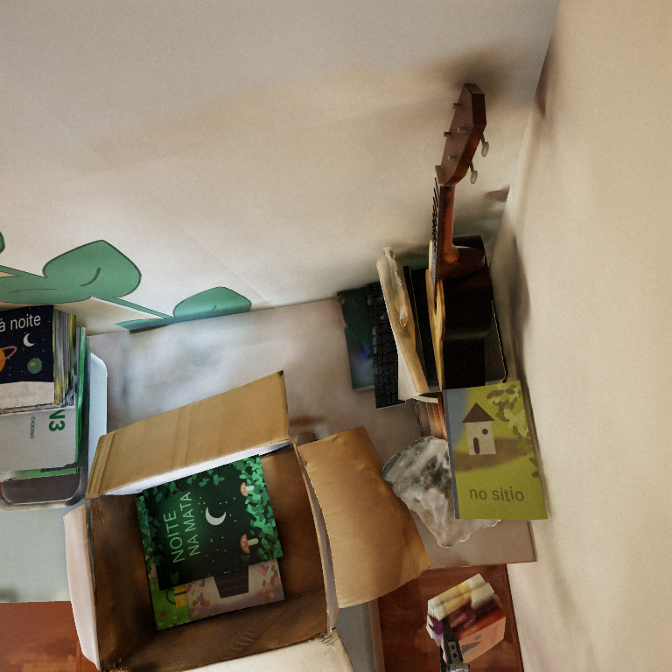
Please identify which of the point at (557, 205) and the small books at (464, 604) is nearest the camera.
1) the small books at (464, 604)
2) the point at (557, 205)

2) the point at (557, 205)

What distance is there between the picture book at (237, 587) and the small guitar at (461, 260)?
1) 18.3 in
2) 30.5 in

2) 30.5 in

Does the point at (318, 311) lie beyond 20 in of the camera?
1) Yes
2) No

1) Yes

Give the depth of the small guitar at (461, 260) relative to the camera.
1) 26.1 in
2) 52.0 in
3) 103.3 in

1) 26.1 in

